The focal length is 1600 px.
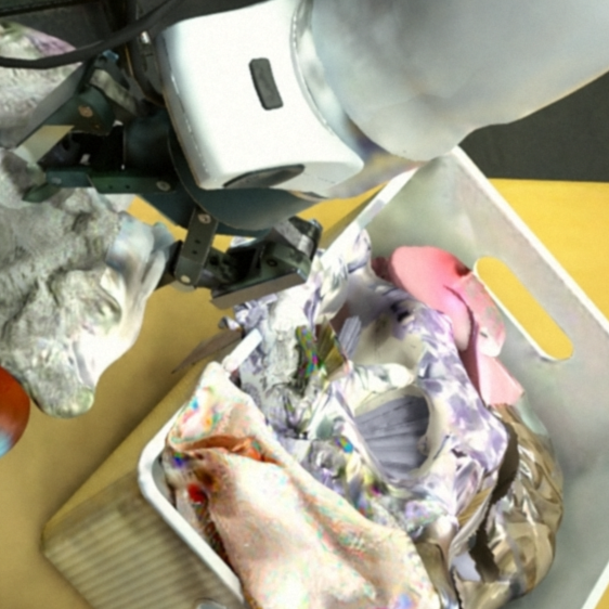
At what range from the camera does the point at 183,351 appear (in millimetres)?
1146

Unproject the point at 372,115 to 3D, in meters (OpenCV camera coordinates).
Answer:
(0.026, -0.072, 0.611)

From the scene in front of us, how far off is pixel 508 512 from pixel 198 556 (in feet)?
0.924

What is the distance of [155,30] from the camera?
48.84 inches

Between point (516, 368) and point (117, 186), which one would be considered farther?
point (516, 368)

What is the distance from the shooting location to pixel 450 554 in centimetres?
108.1

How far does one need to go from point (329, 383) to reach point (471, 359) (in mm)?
204

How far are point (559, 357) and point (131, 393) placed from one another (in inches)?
16.59

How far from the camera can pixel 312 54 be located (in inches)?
24.19

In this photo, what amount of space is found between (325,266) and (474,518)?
0.201 meters

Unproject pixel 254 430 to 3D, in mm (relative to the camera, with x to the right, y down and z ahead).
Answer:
(-29, 73, 931)

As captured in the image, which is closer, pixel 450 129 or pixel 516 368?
pixel 450 129

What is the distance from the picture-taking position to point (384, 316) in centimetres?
112.2

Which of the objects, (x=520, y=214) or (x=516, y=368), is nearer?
(x=516, y=368)

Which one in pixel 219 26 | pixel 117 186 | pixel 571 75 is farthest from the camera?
pixel 117 186

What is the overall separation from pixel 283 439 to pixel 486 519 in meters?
0.207

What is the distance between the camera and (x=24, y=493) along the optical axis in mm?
1037

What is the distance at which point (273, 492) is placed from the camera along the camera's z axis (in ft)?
2.963

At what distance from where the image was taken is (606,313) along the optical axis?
141.6 centimetres

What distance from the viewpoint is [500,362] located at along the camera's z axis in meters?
1.210

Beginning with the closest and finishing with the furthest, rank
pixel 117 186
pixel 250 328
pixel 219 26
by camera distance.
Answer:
pixel 219 26
pixel 117 186
pixel 250 328

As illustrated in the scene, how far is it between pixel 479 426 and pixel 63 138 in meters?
0.449

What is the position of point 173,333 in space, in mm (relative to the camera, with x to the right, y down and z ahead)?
(-93, 21, 1147)
